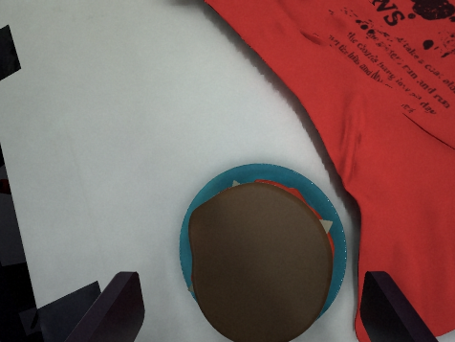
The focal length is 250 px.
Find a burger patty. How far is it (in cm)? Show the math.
Position in the image: (245, 225)
Opposite edges: (191, 269), (332, 258)
Size in pixels = √((332 - 191)² + (269 - 258)²) = 141 px
Real size ≈ 6.3 cm
Depth = focal length × real size / size in pixels = 250 × 6.3 / 141 = 11.2 cm
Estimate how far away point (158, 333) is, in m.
0.158
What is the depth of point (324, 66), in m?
0.162
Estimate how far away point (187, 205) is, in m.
0.170
